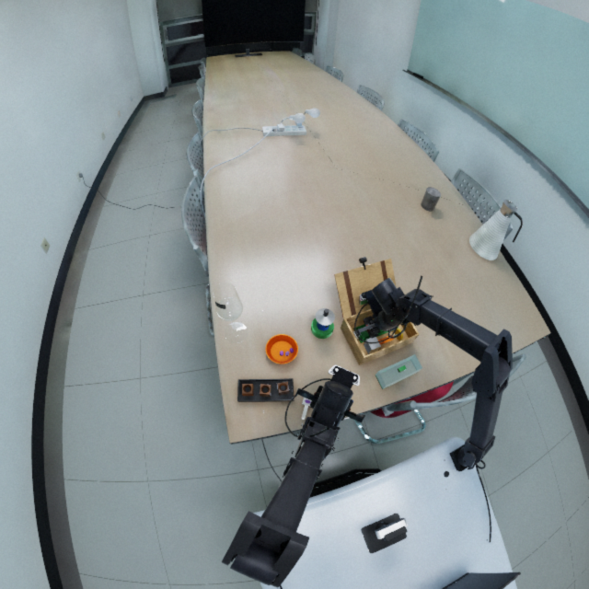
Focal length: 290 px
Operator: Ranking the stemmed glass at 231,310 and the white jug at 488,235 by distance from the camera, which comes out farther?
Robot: white jug
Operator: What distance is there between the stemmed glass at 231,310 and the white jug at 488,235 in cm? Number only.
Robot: 110.0
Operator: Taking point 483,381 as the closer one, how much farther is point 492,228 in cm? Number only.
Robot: 56.4
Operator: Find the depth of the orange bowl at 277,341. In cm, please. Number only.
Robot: 87.8
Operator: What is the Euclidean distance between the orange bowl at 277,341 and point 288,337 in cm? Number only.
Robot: 3.7
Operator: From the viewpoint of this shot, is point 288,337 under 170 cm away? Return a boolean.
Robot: true
